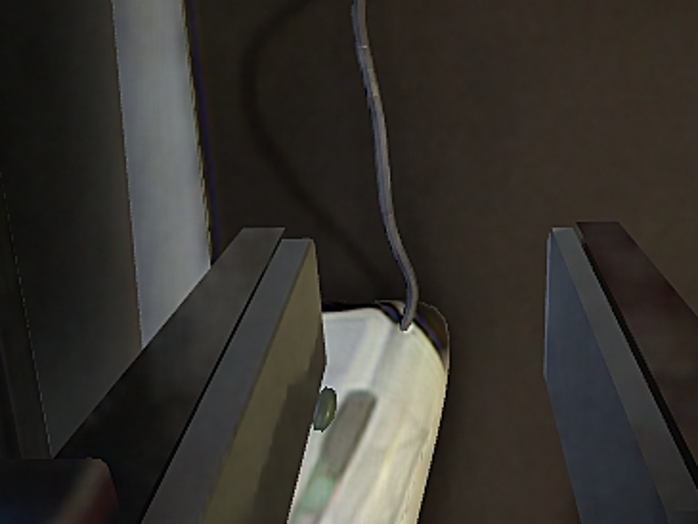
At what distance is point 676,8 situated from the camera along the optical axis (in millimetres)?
209

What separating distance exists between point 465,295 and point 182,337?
0.17 metres

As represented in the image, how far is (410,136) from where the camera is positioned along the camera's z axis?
220 mm

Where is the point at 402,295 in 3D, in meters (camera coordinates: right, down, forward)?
(0.016, 0.010, 0.222)

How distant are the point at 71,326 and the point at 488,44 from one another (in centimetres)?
13.1

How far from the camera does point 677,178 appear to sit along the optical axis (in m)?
0.21

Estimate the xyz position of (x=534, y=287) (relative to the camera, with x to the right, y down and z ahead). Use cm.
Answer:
(5.5, 0.8, 21.7)

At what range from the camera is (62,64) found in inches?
7.53

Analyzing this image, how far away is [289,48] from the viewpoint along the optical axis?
223 mm

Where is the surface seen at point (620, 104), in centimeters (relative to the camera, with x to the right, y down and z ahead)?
(7.7, -4.4, 21.2)

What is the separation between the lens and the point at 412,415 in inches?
7.92

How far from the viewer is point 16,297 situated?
107mm

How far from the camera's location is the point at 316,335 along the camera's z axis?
74 millimetres

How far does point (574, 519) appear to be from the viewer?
218 millimetres

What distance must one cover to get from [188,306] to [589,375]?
0.101 feet
